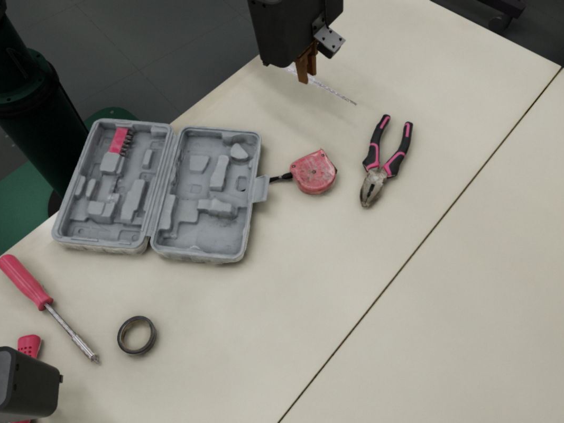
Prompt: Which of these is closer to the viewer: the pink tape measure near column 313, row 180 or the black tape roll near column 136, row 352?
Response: The black tape roll is nearer.

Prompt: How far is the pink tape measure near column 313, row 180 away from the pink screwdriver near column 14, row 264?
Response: The distance is about 38.6 centimeters.

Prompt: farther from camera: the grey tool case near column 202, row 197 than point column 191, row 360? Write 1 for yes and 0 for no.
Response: 1

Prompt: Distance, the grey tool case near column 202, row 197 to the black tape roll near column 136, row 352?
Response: That's roughly 21.4 centimeters.

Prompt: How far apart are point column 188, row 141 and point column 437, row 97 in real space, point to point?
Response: roughly 39.2 centimeters

